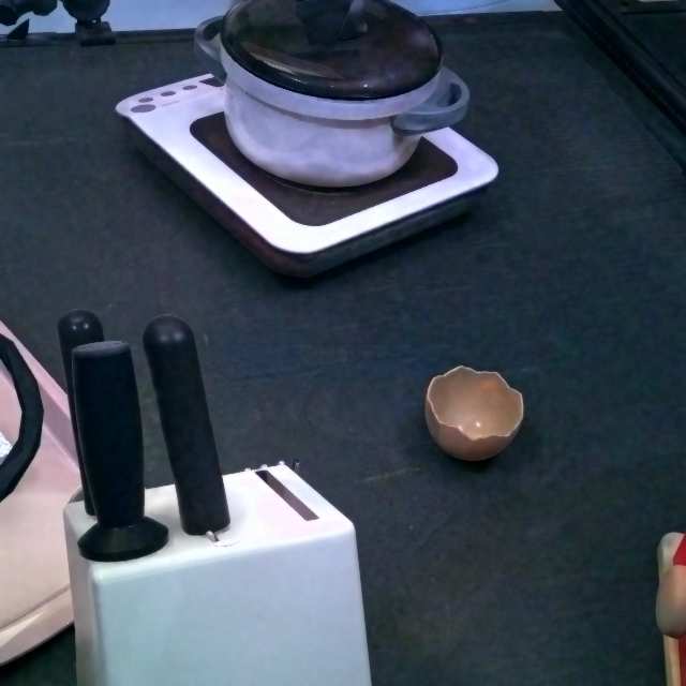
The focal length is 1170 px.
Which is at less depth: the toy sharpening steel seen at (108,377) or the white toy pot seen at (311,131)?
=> the toy sharpening steel
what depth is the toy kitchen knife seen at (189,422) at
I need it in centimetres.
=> 30.0 cm
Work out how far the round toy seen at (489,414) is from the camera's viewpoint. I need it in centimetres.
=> 52.8 cm
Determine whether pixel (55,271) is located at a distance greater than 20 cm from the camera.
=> yes
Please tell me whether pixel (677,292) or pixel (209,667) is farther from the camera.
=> pixel (677,292)
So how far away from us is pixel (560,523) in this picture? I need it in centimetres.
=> 49.8 cm
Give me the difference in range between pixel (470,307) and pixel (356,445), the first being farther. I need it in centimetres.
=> 8.2 cm
